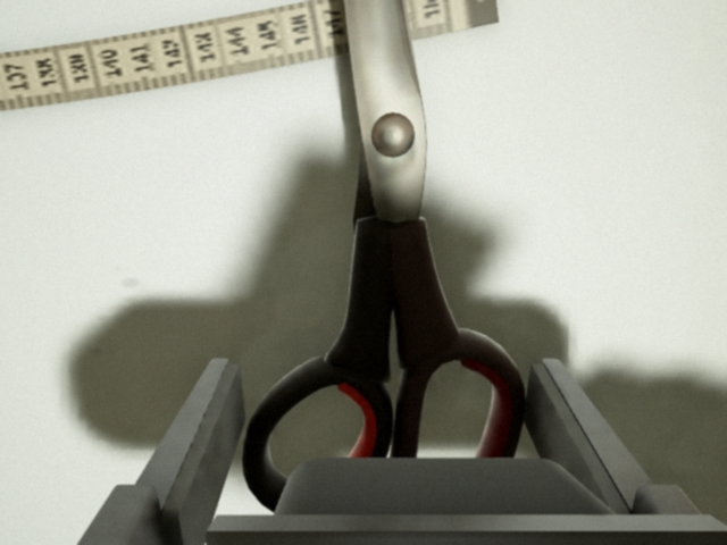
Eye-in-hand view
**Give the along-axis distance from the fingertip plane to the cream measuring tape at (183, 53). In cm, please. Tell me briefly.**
Approximately 6.1 cm.

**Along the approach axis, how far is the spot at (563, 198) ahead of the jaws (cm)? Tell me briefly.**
5.9 cm forward.

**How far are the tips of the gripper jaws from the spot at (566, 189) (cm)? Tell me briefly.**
About 9.4 cm.

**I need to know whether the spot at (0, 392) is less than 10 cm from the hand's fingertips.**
no

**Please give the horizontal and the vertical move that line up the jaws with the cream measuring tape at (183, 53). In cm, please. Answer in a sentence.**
Go 6.1 cm left and 8.1 cm up.

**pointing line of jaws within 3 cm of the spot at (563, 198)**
no

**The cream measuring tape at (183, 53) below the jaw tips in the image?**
No.

